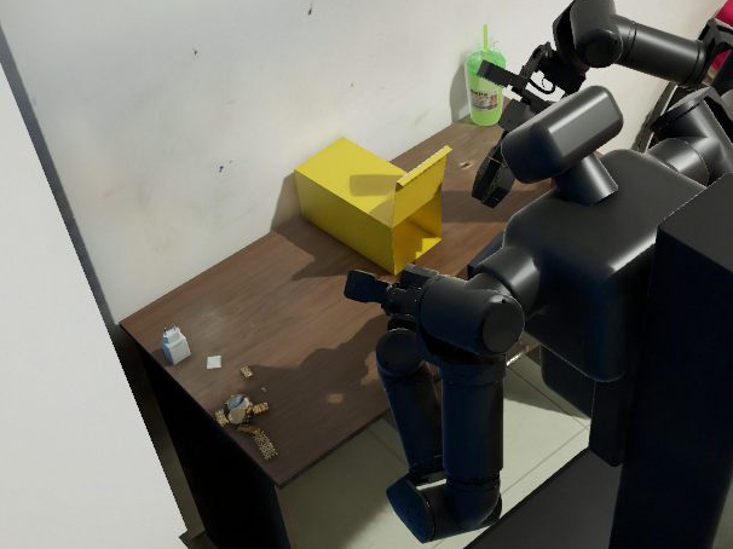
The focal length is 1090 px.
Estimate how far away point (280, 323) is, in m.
2.04
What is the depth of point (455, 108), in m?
2.38
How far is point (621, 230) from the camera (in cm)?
142.3
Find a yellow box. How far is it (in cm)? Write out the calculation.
Location: (338, 186)
Edge pixels: (300, 200), (441, 212)
Size in pixels = sqrt((441 - 300)**2 + (212 - 200)**2) = 142 px
Real size ~ 29.2 cm
Distance from the camera = focal length * real size / size in pixels = 1090 * 29.2 / 142 = 224.1 cm
